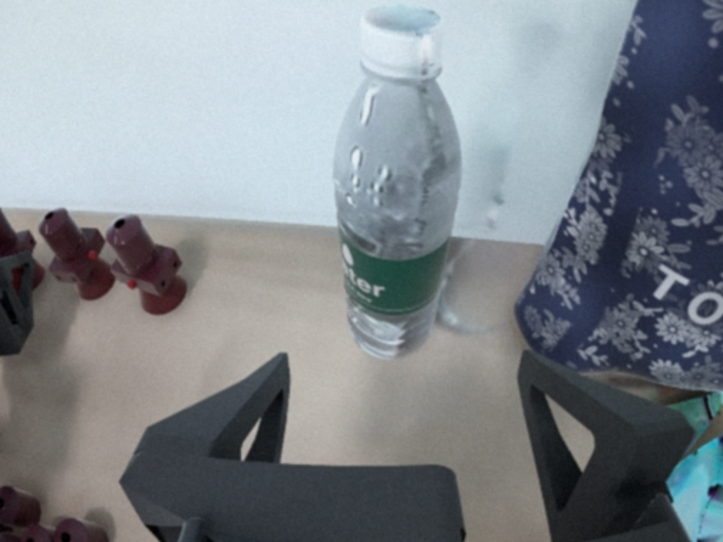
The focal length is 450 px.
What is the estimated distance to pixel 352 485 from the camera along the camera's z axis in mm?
81

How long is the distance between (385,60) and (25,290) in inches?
13.94

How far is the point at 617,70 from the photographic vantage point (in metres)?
0.149

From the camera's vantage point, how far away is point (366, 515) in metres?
0.075

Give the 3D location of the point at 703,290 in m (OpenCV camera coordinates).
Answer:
(0.169, 0.010, 0.177)

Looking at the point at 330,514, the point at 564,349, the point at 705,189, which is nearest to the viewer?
the point at 330,514

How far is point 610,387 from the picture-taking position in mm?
113

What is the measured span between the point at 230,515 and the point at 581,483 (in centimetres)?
9.5

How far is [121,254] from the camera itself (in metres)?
0.286

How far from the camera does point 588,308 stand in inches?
9.68

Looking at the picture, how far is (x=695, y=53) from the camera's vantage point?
4.44 inches

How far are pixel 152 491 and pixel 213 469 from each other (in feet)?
0.046

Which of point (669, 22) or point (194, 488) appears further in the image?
point (669, 22)

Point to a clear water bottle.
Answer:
(392,267)

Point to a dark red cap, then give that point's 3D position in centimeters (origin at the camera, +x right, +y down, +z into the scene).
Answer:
(7, 506), at (-24.4, 16.3, 21.2)

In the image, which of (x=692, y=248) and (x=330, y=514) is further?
(x=692, y=248)

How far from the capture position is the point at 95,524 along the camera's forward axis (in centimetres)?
23.5

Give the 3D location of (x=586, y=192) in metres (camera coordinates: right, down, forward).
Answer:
(0.113, -0.039, 0.205)

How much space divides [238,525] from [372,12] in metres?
0.165
